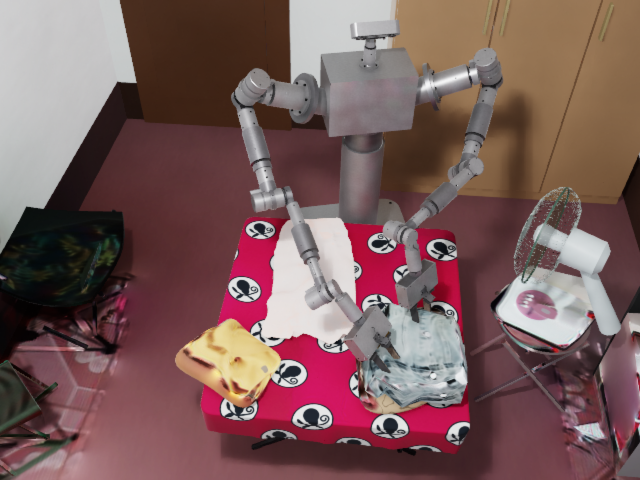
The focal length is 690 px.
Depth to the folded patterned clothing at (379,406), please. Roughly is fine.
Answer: 2.1 m
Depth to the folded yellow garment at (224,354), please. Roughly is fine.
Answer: 2.1 m
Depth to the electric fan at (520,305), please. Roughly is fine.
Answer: 2.4 m
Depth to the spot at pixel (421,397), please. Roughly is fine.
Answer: 2.1 m
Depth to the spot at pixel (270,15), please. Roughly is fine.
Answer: 3.4 m
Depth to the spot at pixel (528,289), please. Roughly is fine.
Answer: 2.5 m
